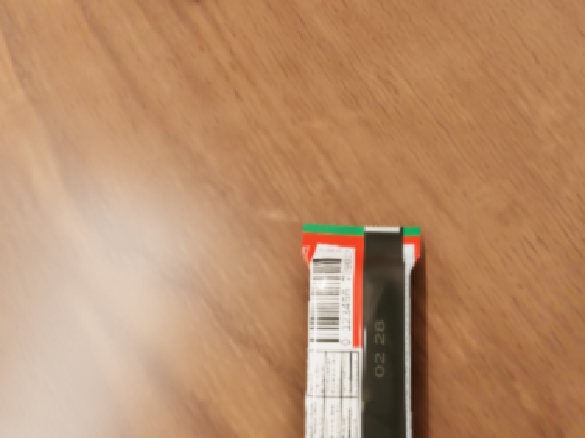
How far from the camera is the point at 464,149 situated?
10.7cm

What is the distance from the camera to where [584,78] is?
0.105 meters

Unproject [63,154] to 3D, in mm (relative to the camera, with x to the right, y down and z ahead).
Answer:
(-72, -19, 135)

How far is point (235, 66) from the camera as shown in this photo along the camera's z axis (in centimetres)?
13.2

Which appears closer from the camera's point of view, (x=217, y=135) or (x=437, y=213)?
(x=437, y=213)

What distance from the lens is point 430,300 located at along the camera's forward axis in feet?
0.314

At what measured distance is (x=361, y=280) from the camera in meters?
0.093

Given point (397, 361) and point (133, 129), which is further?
point (133, 129)

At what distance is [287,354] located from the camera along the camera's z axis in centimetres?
10.0

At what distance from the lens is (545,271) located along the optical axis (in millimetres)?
90

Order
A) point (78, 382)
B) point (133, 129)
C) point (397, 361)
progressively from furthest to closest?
point (133, 129), point (78, 382), point (397, 361)

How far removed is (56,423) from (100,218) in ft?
0.208

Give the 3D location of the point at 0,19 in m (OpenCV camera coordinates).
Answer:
(-0.097, -0.067, 0.155)

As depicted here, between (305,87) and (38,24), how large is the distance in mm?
98

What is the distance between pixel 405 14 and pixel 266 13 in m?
0.049

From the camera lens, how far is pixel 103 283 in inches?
4.69

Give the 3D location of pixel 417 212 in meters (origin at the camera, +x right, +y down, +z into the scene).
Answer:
(0.042, -0.002, 0.104)

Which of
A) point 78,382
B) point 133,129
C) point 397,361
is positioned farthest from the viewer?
point 133,129

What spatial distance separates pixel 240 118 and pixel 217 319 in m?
0.067

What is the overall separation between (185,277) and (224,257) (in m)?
0.014

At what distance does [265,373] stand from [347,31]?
0.118m

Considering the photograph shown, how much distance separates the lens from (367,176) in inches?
4.38

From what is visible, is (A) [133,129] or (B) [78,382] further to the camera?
(A) [133,129]
